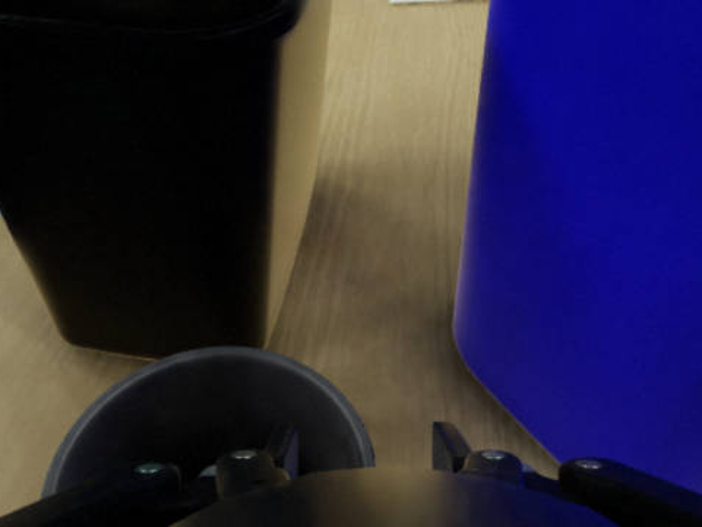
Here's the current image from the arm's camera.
Question: Is distance camera to the spot at pixel (22, 273) smaller than 57 centimetres?
Answer: Yes.

Question: Which of these two is further from the camera: the spot at pixel (628, 152), the spot at pixel (512, 388)?
Answer: The spot at pixel (512, 388).

Question: Camera-to-spot at pixel (258, 100) range? In centimetres, please. Round it. Don't use digits.
Answer: Nineteen centimetres.

Question: Camera distance of the spot at pixel (3, 186)? In centimetres, please. Round it. Don't use digits.
Answer: Twenty-two centimetres.

Question: what is distance of the spot at pixel (399, 420) to the camera
In centimetres, please. Round it. Don't use digits.
Answer: Twenty-seven centimetres.

Question: How much distance separates the camera from the spot at pixel (29, 306)? In centimetres, please. Round it. Don't use digits.
Answer: Thirty centimetres.

Question: Distance from the spot at pixel (258, 100) to the spot at pixel (512, 388)? In centimetres, please. Round it. Don't use digits.
Answer: Fifteen centimetres.

